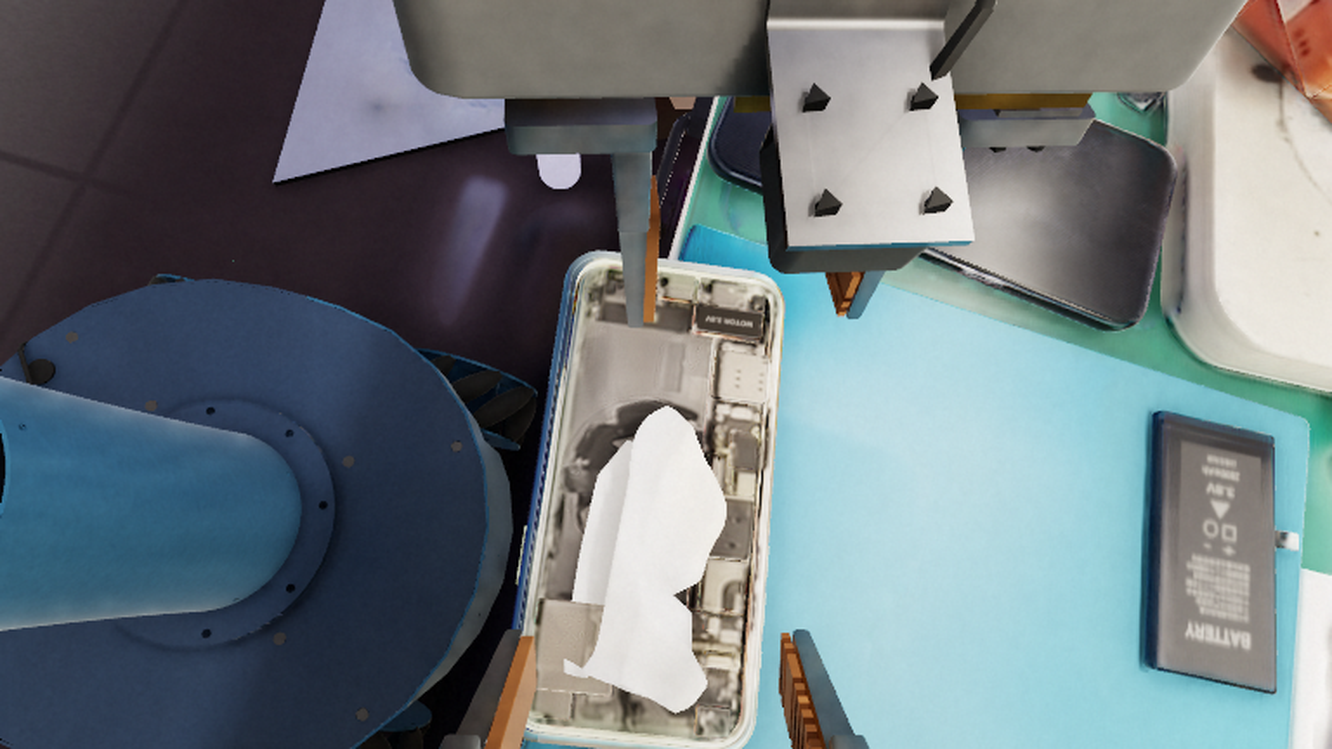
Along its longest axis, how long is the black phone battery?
about 0.084 m
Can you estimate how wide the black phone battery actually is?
about 0.042 m
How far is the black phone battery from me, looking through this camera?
about 0.222 m
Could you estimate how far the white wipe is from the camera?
about 0.204 m
